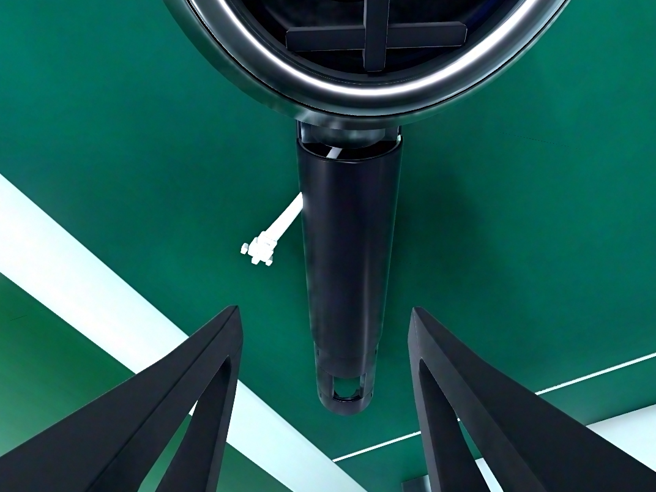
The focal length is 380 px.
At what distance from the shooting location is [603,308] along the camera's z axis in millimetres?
209

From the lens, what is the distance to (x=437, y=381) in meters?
0.088

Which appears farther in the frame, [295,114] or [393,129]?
[393,129]

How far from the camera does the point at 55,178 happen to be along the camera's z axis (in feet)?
0.566

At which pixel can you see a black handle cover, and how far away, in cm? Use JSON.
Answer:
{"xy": [335, 253], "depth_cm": 13.6}

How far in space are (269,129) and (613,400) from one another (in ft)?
0.884

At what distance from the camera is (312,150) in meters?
0.139

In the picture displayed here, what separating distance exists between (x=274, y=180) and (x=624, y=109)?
0.482 ft

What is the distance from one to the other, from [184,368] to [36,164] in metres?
0.152

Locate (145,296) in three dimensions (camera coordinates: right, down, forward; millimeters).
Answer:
(-100, 28, 208)

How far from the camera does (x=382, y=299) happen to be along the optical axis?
16.2cm

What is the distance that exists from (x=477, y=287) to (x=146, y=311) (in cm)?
18.1

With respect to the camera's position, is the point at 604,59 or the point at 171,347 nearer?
the point at 604,59

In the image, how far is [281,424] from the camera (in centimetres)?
26.6

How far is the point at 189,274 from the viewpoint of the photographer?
20.0 centimetres

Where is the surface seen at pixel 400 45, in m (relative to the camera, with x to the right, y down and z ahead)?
(0.011, -0.030, 0.057)

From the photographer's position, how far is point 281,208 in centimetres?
17.9
